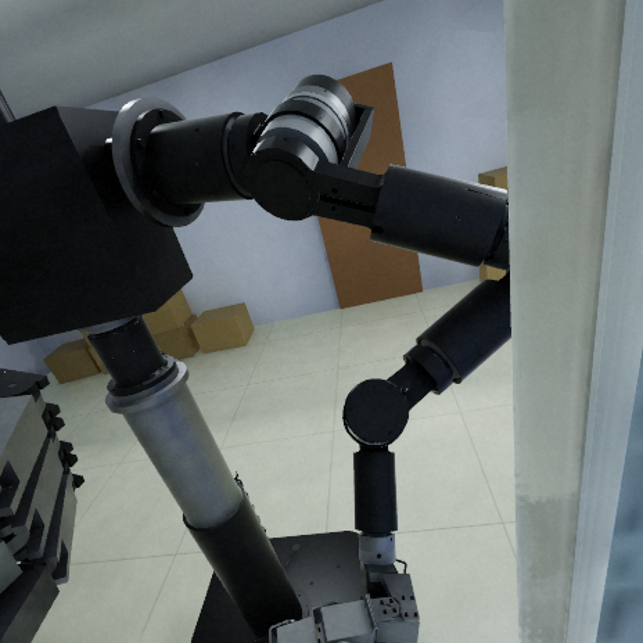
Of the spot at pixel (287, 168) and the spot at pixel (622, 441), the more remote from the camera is the spot at pixel (287, 168).
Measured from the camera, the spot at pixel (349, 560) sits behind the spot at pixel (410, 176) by 81.6 centimetres.
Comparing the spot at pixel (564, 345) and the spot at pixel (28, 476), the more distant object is the spot at pixel (28, 476).
